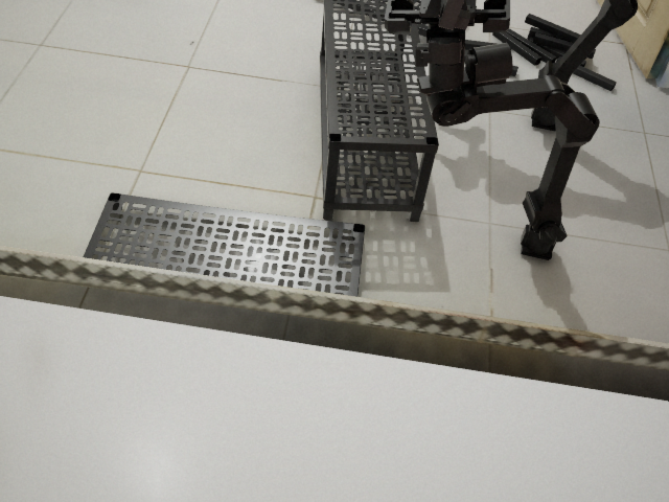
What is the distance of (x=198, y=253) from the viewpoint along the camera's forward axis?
1.457m

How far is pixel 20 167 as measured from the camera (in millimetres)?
1621

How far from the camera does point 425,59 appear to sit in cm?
106.9

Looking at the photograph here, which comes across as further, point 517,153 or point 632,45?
point 632,45

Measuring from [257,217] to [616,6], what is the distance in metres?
0.892

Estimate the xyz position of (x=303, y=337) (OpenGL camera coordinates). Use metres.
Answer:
(-0.060, -0.167, -1.388)

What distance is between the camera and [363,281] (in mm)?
1484

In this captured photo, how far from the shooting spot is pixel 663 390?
4.493 ft

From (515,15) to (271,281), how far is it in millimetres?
1248

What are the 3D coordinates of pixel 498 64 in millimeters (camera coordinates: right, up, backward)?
(261, 298, -1146)

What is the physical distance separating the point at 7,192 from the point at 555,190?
1160mm

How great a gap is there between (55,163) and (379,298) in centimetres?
80.6

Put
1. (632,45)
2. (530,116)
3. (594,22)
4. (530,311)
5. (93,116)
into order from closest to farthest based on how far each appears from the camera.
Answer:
(530,311) → (594,22) → (93,116) → (530,116) → (632,45)

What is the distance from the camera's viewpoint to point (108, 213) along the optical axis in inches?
59.11

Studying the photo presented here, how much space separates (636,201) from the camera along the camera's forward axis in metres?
1.694

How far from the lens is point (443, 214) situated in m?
1.622

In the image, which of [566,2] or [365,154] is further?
[566,2]
